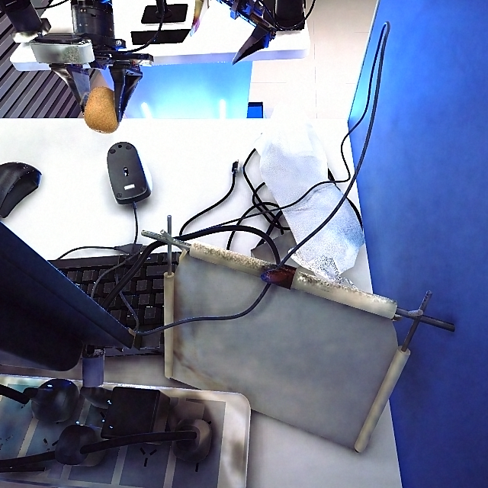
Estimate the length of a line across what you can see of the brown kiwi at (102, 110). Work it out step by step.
Actual size ≈ 4.6 cm
Edge pixels: (83, 114), (114, 108)
Size in the image = √((114 - 83)² + (114 - 108)²) = 32 px
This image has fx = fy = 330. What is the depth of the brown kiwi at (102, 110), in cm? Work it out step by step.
Distance from the camera = focal length × actual size / size in the image = 330 × 4.6 / 32 = 47.4 cm
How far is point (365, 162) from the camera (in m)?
0.47
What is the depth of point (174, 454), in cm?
28.7
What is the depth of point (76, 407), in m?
0.32
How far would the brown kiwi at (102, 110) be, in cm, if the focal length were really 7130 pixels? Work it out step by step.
Distance from the camera = focal length × actual size / size in the image = 7130 × 4.6 / 32 = 1024.9 cm
